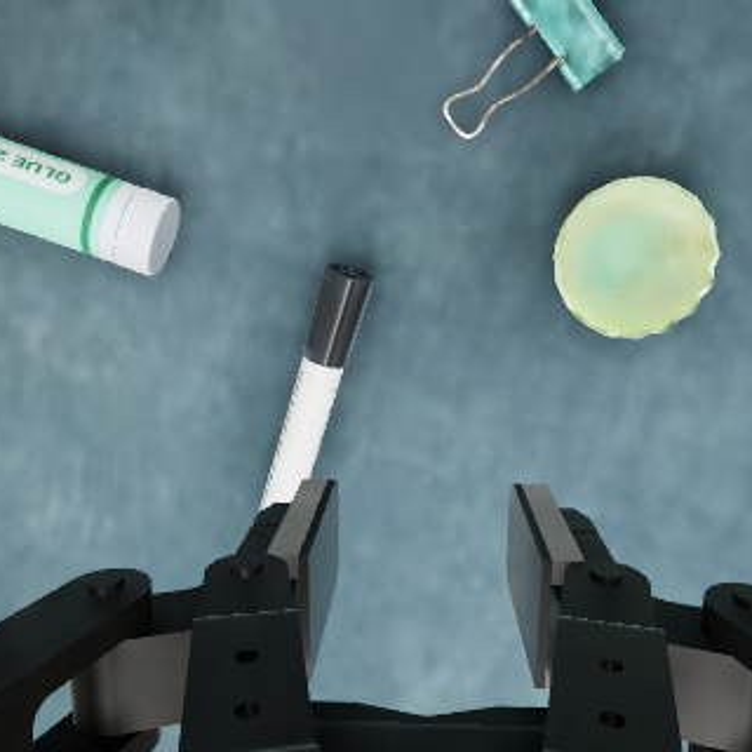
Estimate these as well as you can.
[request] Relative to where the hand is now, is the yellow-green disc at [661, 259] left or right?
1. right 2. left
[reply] 1.
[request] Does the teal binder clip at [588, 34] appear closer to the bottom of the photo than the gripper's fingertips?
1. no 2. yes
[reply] 1.
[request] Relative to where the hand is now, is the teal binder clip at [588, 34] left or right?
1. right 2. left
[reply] 1.
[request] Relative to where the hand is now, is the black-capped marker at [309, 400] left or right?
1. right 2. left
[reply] 2.
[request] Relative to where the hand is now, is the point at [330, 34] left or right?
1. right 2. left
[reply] 2.
